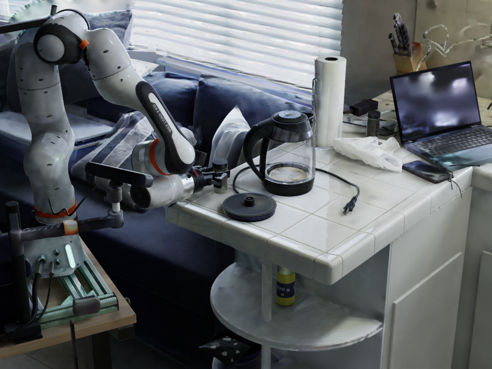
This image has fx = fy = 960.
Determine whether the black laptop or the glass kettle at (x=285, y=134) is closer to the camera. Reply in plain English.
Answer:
The glass kettle is closest.
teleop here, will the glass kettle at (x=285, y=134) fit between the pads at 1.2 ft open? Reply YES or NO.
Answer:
YES
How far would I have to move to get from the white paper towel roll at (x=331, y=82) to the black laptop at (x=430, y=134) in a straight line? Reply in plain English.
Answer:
They're about 1.3 ft apart.
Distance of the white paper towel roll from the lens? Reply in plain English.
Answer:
The depth is 9.8 ft.
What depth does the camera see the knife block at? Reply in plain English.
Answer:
The camera is 11.3 ft from the knife block.
